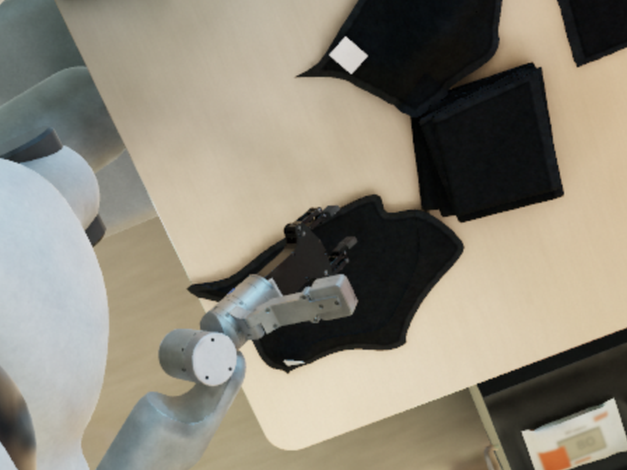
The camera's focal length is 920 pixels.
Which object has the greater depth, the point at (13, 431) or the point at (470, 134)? point at (470, 134)
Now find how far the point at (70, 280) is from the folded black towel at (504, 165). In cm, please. 63.5
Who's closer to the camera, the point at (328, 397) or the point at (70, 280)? point at (70, 280)
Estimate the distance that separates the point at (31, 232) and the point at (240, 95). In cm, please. 49.7
